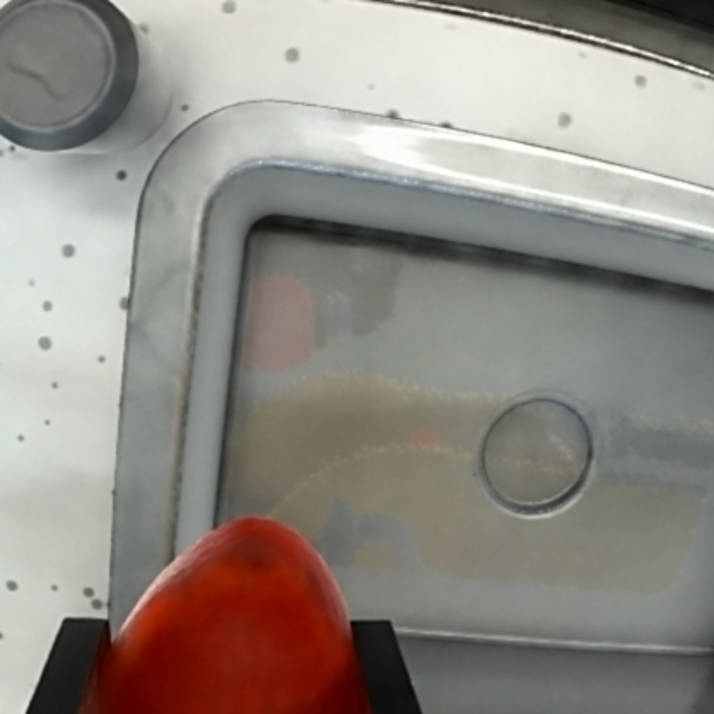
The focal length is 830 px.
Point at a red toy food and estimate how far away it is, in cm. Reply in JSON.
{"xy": [260, 619], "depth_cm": 11.0}
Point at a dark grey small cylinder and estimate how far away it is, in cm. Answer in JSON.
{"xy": [46, 101], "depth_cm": 11.8}
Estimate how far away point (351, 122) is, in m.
0.166
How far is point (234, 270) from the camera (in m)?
0.227
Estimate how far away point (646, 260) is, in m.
0.206
